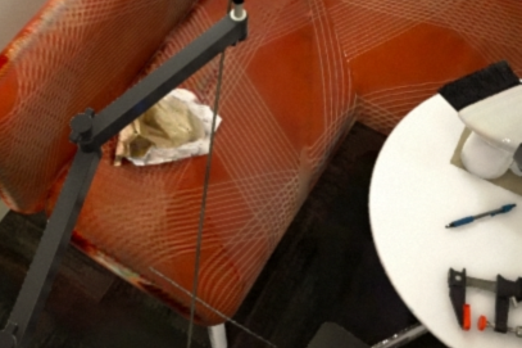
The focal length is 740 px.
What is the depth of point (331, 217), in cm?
216.8
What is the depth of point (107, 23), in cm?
168.2
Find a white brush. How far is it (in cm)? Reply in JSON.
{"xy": [471, 96], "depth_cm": 134.5}
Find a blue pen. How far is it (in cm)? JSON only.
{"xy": [473, 218], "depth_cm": 136.5}
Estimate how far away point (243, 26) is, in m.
0.868
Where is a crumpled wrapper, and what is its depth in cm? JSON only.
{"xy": [168, 154], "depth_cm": 177.3}
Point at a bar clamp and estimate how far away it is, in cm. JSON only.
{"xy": [500, 319], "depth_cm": 126.9}
